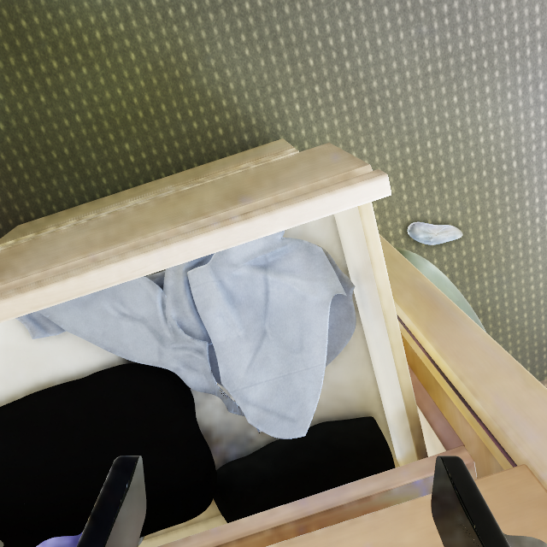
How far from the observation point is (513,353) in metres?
1.410

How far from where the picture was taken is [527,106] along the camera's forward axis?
3.744 ft

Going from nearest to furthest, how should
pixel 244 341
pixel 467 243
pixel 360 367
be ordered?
pixel 244 341 < pixel 360 367 < pixel 467 243

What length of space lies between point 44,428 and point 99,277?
30.3cm

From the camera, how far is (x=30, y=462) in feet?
1.940

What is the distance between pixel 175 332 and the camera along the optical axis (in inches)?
21.85

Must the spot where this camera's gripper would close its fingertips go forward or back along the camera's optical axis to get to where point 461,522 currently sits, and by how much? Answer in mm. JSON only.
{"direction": "back", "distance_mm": 36}

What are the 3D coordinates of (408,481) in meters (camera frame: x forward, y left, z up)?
(0.491, -0.136, -0.210)

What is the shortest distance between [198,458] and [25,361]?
0.812 ft

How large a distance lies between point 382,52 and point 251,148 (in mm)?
349

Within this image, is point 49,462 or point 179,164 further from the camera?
point 179,164

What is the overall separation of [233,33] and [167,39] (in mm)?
137

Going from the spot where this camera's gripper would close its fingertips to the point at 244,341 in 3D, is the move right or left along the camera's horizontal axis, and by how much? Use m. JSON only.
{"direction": "left", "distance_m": 0.037}

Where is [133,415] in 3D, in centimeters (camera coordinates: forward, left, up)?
(59.0, 17.0, -17.3)

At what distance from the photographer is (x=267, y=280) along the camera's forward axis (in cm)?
53.2

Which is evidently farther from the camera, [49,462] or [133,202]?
[133,202]

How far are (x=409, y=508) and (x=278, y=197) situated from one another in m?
0.282

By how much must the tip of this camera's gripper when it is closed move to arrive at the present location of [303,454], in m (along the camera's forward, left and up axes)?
(0.505, -0.037, -0.188)

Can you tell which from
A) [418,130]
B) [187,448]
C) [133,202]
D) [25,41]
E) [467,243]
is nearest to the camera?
[187,448]

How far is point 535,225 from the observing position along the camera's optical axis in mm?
1262

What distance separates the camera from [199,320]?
552 mm

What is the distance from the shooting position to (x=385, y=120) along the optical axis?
1.110 metres

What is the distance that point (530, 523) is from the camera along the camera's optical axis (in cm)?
35.5

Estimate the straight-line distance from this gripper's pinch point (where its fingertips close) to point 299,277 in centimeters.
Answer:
37.5

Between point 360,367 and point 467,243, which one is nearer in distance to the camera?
point 360,367

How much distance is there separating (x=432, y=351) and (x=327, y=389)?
0.171m

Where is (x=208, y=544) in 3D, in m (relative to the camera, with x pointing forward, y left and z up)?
(0.494, 0.066, -0.275)
